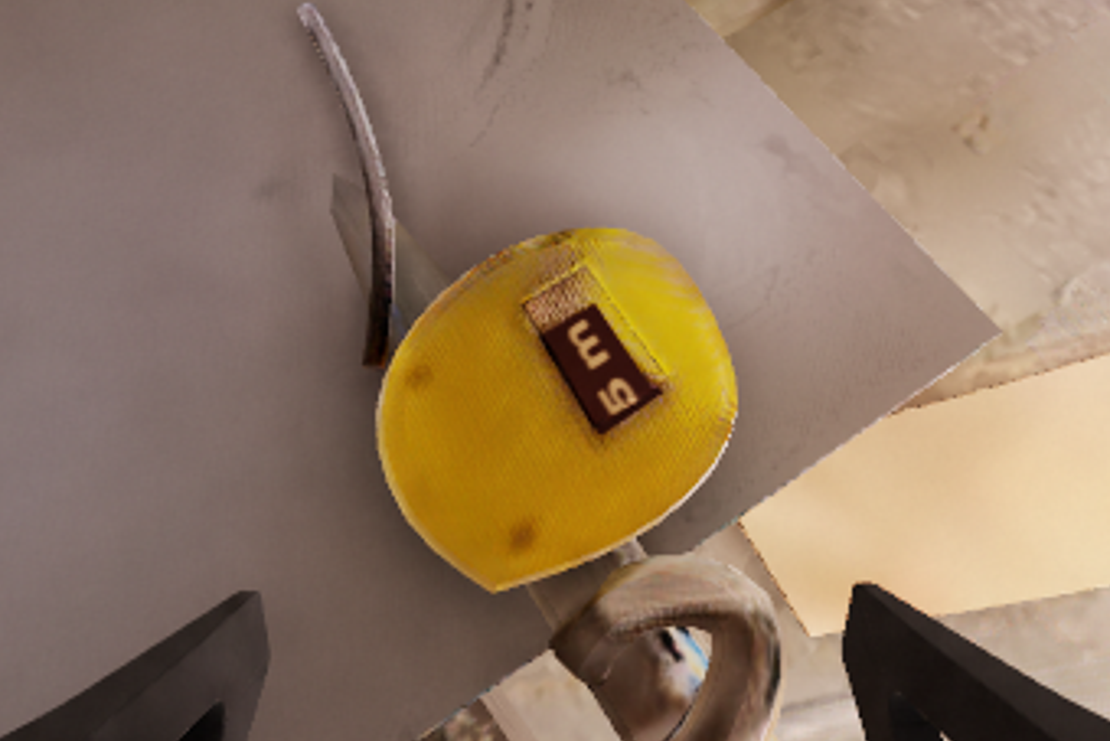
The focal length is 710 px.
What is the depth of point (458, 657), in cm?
16.8
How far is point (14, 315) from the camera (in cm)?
18.2
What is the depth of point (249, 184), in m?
0.20
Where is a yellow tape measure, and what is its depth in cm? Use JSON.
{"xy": [599, 425], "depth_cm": 15.0}
